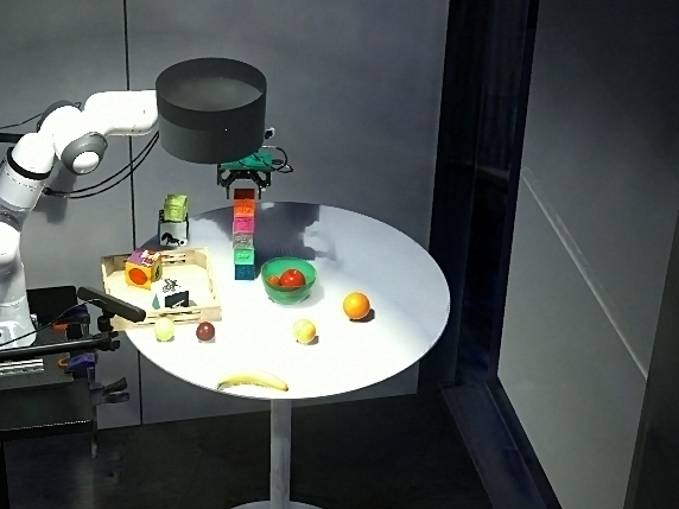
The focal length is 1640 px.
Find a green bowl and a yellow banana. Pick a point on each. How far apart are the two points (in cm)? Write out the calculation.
Green bowl: pixel (294, 263), depth ≈ 451.8 cm
Yellow banana: pixel (270, 381), depth ≈ 415.4 cm
Gap in the image plane ≈ 30.7 cm
Depth gap = 451.8 - 415.4 = 36.4 cm
Distance = √(gap in the image plane² + depth gap²) = √(30.7² + 36.4²) = 47.6 cm
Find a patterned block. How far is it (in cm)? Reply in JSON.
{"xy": [179, 237], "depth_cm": 468.3}
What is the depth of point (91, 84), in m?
4.909
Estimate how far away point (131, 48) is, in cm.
486.1
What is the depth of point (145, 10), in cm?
479.9
